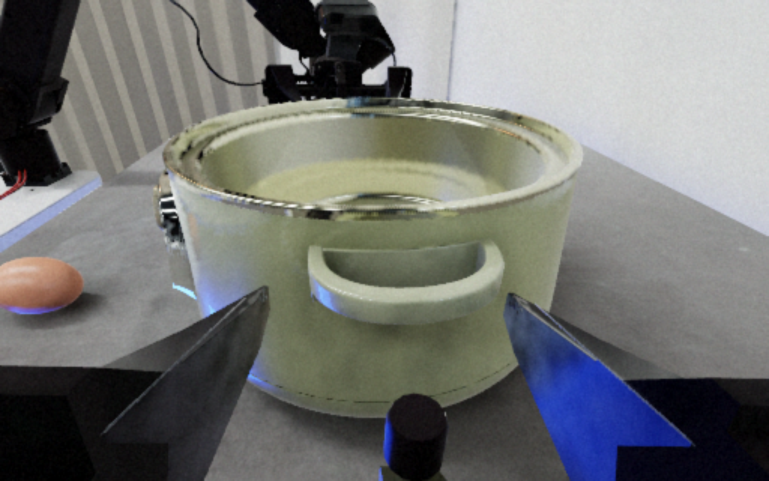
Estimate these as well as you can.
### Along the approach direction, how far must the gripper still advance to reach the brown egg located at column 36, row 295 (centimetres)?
11.7 centimetres or so.

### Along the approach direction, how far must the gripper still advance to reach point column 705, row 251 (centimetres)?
20.8 centimetres or so.

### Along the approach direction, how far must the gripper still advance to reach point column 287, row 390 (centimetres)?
2.3 centimetres or so.

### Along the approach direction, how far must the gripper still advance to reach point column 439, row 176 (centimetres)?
21.7 centimetres or so.

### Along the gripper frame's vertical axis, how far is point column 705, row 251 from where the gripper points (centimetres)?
Move 8.5 centimetres down.

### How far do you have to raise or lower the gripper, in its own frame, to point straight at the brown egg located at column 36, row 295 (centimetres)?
Go 6.8 centimetres down.

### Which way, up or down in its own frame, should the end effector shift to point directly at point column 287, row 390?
You'd move down.

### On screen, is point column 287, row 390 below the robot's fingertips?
Yes.

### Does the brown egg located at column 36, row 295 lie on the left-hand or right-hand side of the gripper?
Left for the brown egg located at column 36, row 295.

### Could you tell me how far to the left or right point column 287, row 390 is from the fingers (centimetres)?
It's 4.9 centimetres left.

